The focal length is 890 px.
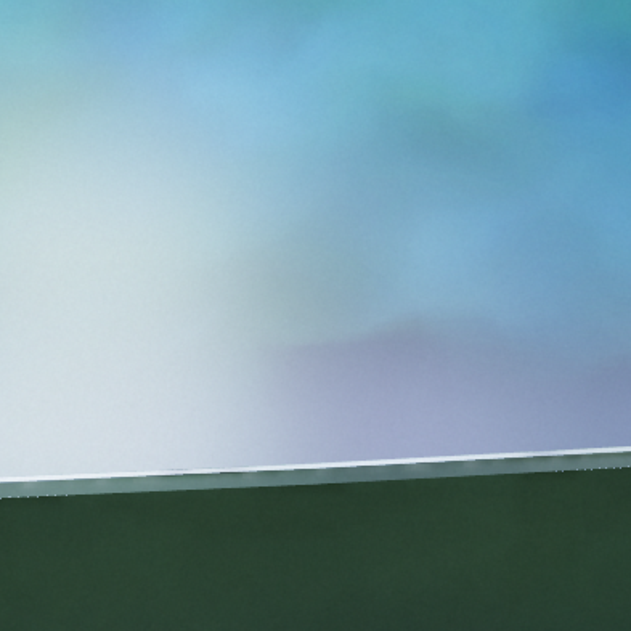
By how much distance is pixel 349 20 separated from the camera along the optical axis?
0.299 meters

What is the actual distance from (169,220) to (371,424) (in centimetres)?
8.8

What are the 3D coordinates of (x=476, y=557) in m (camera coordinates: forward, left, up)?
(0.975, -0.174, -0.263)

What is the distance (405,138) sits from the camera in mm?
283

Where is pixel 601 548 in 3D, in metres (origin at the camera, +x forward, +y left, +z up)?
(0.978, -0.311, -0.253)

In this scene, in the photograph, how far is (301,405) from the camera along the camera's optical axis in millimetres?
254

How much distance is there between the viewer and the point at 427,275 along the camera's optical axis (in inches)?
10.53

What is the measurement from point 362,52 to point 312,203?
0.058 metres

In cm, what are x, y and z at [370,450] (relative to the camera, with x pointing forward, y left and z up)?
(25.0, -1.5, -3.8)

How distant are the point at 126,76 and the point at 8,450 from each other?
126mm

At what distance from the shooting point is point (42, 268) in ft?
0.882

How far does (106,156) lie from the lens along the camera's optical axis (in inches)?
11.09

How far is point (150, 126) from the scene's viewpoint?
0.285m

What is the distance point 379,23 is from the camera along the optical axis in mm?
298

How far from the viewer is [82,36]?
29.7 cm
